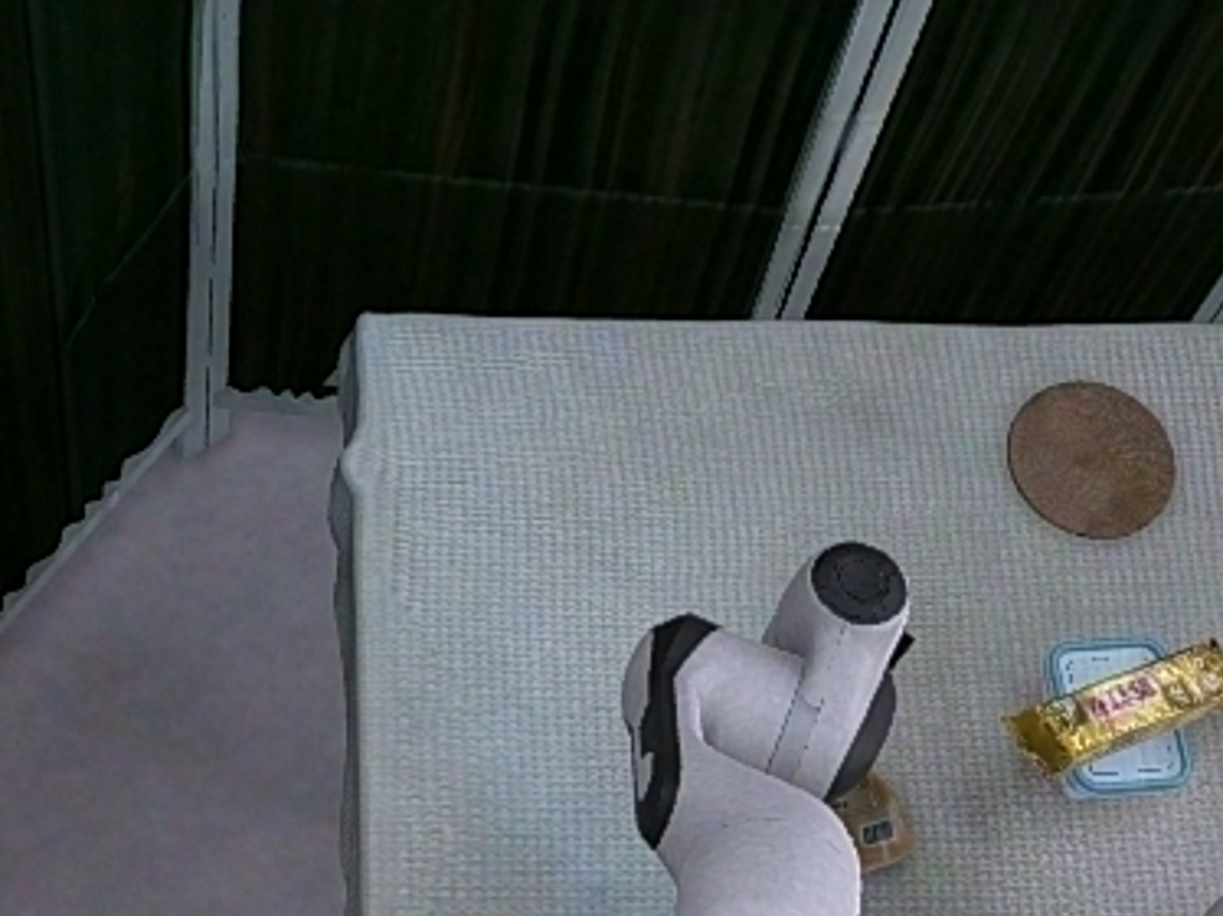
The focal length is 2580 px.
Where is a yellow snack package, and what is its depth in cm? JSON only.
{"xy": [1139, 718], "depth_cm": 222.3}
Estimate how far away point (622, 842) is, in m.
2.226
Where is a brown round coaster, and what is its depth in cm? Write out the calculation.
Location: (1077, 469)
Edge pixels: (1014, 421), (1170, 499)
Apparent size = √((1170 − 1014)² + (499 − 421)²) = 174 px
Actual size ≈ 16.4 cm
Distance = focal length × actual size / apparent size = 2580 × 16.4 / 174 = 243.2 cm
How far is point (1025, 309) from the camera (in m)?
2.896
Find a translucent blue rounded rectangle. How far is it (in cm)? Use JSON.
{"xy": [1149, 760], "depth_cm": 226.4}
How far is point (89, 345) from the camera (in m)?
2.603
